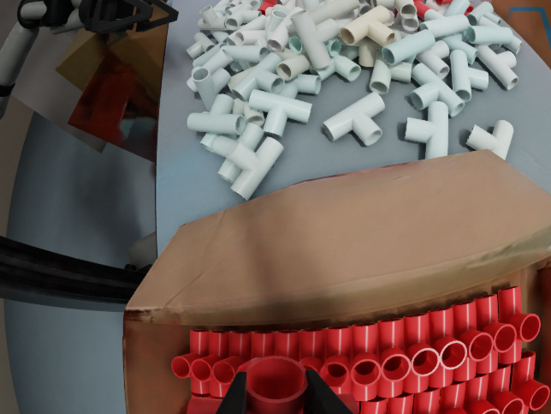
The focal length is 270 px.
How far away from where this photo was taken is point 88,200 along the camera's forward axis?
1.371m

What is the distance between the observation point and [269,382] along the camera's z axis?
0.098m

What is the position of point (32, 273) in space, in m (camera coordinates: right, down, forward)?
(-0.471, 0.139, 0.361)

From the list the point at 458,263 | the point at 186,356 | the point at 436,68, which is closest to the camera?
the point at 458,263

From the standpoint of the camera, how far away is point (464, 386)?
0.156m

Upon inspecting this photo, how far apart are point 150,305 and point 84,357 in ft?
4.778

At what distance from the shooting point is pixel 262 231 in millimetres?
209

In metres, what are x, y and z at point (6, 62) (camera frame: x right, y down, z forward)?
(-0.454, -0.240, 0.239)

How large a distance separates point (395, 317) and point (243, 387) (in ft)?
0.628

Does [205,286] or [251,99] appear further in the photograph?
[251,99]

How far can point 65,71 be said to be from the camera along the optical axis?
2.749 ft

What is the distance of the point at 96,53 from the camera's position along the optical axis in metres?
0.818

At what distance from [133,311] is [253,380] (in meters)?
0.143

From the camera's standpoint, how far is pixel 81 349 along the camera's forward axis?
105.3 cm

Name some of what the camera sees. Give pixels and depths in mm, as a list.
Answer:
- red tee (390,331): 194 mm
- white tee (262,101): 294 mm

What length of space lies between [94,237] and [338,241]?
1.504 m

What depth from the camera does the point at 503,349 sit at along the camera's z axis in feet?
0.455
